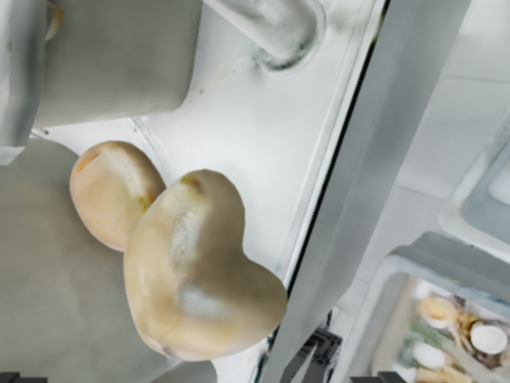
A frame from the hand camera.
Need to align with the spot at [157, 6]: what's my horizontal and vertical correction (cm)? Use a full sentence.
To center the spot at [157, 6] on the tool axis, the gripper moves 2.1 cm left and 13.0 cm up.

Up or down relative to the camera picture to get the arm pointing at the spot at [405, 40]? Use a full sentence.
Per the wrist feed, pointing the jaws at the spot at [405, 40] needs a move up.

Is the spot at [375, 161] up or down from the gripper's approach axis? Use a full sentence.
In the end effector's frame, pointing straight at the spot at [375, 161] requires the gripper to move up.

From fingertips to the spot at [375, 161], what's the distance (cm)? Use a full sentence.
The gap between the jaw tips and the spot at [375, 161] is about 42.0 cm.

